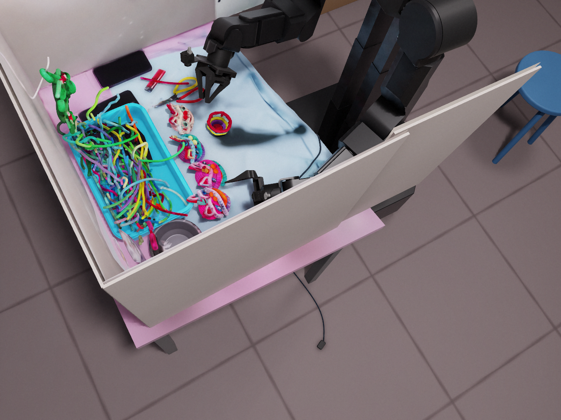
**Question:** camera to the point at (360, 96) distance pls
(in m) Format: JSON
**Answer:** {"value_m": 1.59}

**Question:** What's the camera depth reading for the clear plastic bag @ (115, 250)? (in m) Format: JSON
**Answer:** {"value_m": 1.09}

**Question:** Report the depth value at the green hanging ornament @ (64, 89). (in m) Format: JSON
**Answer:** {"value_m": 0.99}

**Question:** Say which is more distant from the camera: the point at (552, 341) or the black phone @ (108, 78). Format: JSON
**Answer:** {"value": "point at (552, 341)"}

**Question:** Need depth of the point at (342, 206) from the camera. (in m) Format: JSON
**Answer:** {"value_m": 1.18}

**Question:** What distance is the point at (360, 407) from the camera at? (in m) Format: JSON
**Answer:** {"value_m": 1.98}

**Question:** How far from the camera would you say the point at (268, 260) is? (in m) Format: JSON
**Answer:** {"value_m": 1.32}

